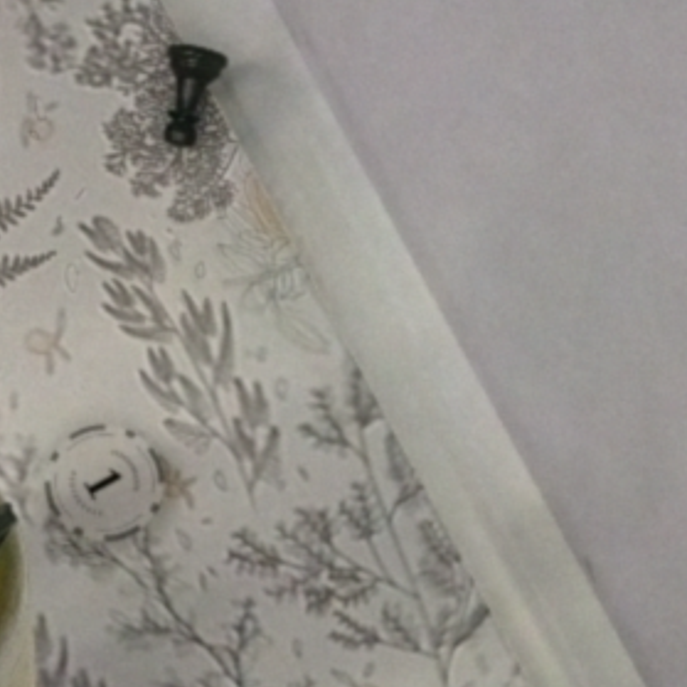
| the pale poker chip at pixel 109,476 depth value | 1.21 m. |
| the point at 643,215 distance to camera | 0.98 m. |
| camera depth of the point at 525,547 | 1.23 m. |
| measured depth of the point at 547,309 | 1.12 m. |
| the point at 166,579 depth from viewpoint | 1.20 m. |
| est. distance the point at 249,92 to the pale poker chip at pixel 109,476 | 0.15 m. |
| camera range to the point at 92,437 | 1.21 m. |
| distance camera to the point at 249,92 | 1.26 m. |
